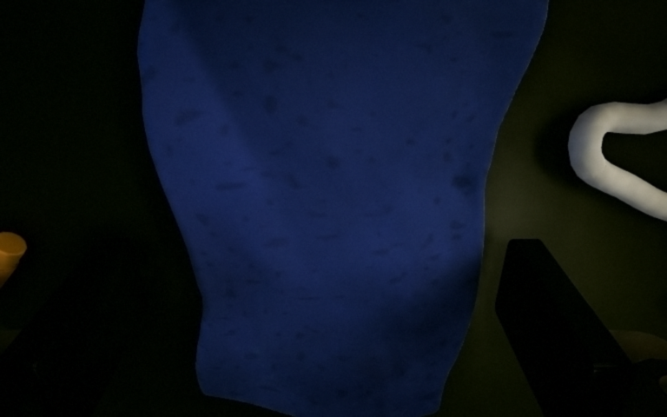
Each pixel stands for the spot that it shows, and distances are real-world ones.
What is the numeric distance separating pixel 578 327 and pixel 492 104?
1.62 inches

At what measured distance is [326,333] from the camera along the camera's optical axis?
102mm

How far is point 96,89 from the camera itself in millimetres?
93

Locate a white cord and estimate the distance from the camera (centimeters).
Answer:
(645, 193), 9.9 centimeters

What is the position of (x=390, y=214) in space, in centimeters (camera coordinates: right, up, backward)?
(1.1, -0.1, -8.7)

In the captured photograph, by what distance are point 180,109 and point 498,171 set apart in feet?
0.229

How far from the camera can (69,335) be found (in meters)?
0.077

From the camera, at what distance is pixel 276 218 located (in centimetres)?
8.6

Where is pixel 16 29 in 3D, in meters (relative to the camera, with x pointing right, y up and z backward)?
(-0.061, 0.035, -0.087)

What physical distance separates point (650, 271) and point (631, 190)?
34 mm

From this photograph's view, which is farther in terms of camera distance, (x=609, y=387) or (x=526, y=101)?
(x=526, y=101)

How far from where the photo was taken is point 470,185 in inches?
3.61

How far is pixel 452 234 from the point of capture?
0.315 feet

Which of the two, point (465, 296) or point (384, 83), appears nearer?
point (384, 83)

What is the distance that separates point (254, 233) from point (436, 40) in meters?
0.048

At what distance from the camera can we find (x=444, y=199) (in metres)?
0.091

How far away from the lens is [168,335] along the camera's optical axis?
127 mm

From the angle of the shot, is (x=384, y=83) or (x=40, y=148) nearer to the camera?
(x=384, y=83)
